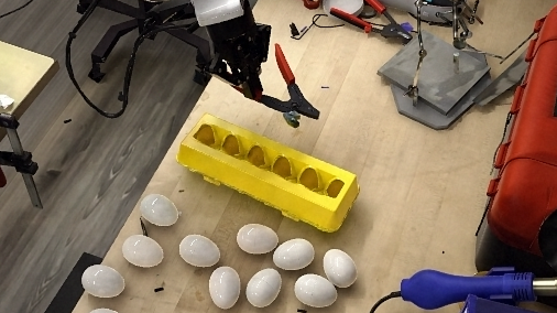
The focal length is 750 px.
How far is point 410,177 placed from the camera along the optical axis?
1.243 m

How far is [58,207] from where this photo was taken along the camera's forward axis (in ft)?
7.549

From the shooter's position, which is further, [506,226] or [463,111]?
[463,111]

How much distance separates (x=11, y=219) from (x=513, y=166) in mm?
1703

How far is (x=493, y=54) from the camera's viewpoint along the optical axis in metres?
1.381

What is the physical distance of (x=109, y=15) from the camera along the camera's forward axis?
2.828 m

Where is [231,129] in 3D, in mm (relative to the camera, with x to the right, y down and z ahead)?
(-76, -44, 1211)

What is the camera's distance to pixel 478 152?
50.36 inches

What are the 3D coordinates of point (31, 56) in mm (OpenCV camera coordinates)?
(-471, -190, 1428)

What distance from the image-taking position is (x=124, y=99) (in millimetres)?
1105

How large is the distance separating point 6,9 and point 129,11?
54.7cm

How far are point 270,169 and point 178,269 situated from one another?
0.217 meters

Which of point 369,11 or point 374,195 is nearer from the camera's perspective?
point 374,195

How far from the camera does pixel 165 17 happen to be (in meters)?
1.097

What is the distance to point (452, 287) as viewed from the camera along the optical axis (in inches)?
39.89

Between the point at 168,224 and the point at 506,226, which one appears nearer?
the point at 506,226

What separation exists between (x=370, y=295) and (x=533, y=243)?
0.258 metres
